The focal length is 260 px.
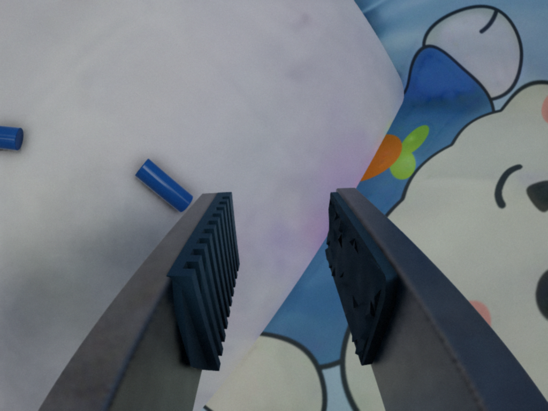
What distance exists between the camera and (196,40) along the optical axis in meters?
0.163

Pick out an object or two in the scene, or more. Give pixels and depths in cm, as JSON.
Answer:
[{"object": "blue peg", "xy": [170, 188], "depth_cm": 15.6}]

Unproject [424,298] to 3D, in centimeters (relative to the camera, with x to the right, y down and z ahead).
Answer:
(1.9, 1.2, 2.7)

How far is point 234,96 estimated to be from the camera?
0.613ft

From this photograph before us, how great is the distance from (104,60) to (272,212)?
6.97 inches

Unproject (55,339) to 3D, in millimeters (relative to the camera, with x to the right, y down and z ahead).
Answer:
(-160, 98, 124)

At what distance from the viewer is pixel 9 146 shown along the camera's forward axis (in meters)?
0.095

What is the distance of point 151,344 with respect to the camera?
0.026 meters

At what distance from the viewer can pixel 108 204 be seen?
14.6 cm

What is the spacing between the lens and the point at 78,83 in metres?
0.123

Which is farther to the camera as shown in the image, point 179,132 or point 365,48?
point 365,48

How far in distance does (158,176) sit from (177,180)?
21mm

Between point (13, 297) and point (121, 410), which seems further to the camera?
point (13, 297)

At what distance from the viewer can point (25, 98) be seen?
0.337ft

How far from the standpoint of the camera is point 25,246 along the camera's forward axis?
11.3 centimetres

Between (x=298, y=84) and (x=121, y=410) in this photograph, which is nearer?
(x=121, y=410)

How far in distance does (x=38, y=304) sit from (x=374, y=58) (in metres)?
0.420

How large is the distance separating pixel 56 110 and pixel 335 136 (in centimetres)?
24.0
